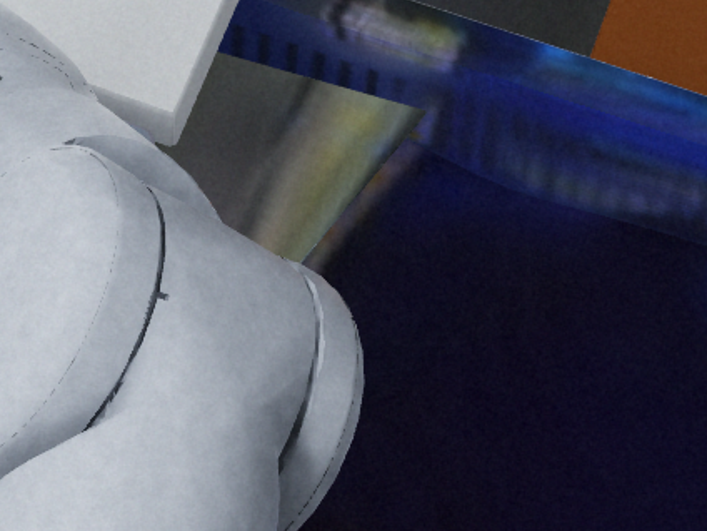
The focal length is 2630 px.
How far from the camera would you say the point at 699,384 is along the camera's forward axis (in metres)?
1.599

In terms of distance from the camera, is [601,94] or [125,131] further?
[601,94]

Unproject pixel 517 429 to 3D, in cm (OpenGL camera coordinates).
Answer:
(9.8, -9.8, -158.3)

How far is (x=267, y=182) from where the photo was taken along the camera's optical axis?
1.511 m

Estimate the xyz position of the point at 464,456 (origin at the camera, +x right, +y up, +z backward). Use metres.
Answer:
(0.065, -0.113, -1.560)

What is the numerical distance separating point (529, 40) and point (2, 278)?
2.786 ft

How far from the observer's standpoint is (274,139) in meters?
1.522

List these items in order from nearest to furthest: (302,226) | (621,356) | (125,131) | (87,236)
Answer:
1. (87,236)
2. (125,131)
3. (302,226)
4. (621,356)

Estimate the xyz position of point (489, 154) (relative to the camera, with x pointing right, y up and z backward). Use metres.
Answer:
(0.084, 0.069, -1.635)

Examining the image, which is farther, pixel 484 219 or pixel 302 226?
pixel 484 219

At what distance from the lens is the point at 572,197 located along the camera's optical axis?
1.648m

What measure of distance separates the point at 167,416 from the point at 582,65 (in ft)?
2.848

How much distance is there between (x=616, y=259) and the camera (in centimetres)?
163.5

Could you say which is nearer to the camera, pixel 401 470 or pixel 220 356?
pixel 220 356

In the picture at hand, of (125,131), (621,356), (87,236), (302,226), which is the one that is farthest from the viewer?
(621,356)

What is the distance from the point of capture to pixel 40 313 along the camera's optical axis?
728 mm

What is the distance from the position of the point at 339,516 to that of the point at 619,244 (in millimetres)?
261

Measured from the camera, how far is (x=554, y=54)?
156.0cm

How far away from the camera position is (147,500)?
28.06 inches

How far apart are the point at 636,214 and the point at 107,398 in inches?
37.08

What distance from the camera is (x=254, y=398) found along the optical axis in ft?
2.440

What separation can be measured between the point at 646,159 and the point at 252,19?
250mm

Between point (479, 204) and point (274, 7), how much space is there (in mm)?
187
